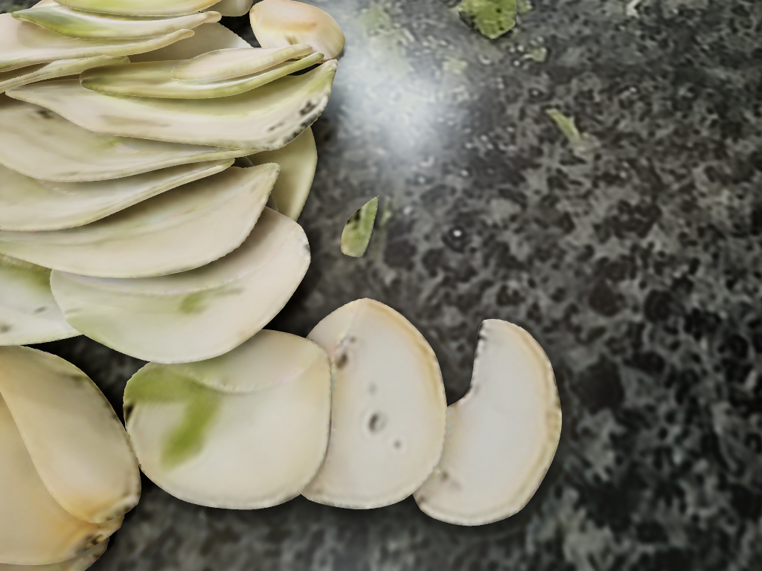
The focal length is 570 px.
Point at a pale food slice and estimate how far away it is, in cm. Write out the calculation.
Pixel: (229, 448)
Edges: (135, 456), (330, 399)
Apparent span = √((330 − 135)² + (456 − 399)²) = 203 px
Physical span ≈ 4.8 cm
Distance from the camera = focal length × physical span ÷ apparent span = 570 × 4.8 ÷ 203 = 13.5 cm
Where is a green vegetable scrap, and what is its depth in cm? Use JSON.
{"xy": [356, 244], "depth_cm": 16.3}
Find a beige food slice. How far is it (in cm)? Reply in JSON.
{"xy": [94, 445], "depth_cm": 13.4}
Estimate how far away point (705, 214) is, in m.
0.171
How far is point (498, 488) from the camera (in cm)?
13.6
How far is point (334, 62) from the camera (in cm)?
16.4
